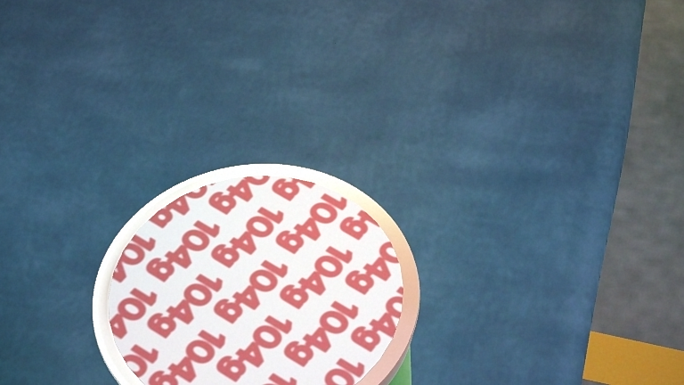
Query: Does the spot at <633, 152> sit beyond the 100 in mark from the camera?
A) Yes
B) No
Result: B
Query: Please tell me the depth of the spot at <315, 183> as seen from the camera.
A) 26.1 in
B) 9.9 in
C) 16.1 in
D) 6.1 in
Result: C
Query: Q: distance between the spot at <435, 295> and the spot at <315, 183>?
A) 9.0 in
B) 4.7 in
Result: A
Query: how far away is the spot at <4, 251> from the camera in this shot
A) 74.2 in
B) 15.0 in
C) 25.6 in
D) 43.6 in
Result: C
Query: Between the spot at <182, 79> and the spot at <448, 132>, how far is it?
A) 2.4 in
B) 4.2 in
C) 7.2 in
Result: B
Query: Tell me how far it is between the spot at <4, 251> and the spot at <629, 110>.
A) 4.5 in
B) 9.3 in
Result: B
